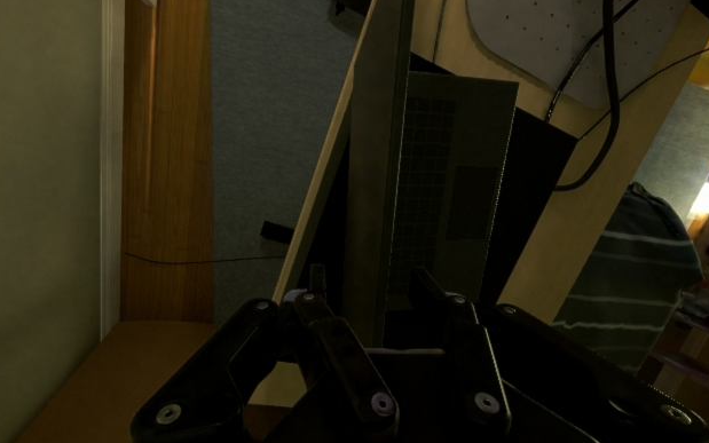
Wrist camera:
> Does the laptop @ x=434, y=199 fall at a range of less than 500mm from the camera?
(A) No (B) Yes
(B)
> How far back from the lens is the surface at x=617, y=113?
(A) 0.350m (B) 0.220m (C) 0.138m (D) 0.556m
(D)
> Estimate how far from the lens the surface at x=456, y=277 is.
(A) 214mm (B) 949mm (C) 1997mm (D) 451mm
(D)
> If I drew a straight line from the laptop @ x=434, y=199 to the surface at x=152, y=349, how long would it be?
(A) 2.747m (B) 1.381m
(B)
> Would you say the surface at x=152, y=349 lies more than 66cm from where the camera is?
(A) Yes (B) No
(A)
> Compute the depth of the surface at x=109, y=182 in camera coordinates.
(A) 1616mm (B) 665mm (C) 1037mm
(C)
